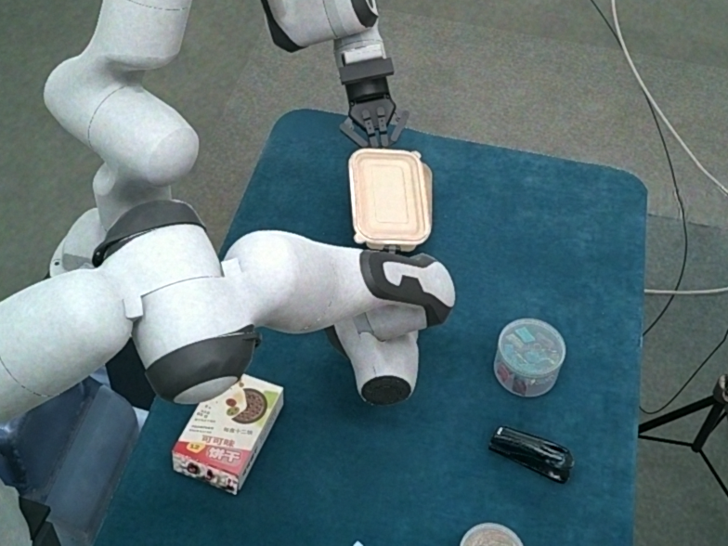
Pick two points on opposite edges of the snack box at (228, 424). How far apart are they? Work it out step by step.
Real size ≈ 16.1 cm
Edges: (201, 479), (253, 377)
Size in the image = √((253 - 201)² + (479 - 377)²) = 114 px
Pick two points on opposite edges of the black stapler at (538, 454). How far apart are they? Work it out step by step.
Real size ≈ 11.8 cm
Edges: (493, 432), (570, 469)
Size in the image = √((570 - 493)² + (469 - 432)²) = 85 px
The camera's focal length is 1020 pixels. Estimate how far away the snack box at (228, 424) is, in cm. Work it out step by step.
Distance from the camera = focal length · real size / size in the image = 1020 · 16.1 / 114 = 144.1 cm
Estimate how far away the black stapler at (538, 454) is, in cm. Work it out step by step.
Distance from the camera = focal length · real size / size in the image = 1020 · 11.8 / 85 = 141.6 cm
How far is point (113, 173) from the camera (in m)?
1.402
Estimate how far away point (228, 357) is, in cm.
101.3
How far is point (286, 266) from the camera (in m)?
1.068
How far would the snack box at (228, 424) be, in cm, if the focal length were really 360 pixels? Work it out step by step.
Distance from the camera = focal length · real size / size in the image = 360 · 16.1 / 114 = 50.8 cm
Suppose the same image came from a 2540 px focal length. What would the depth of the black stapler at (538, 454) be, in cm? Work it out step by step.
Distance from the camera = focal length · real size / size in the image = 2540 · 11.8 / 85 = 352.6 cm
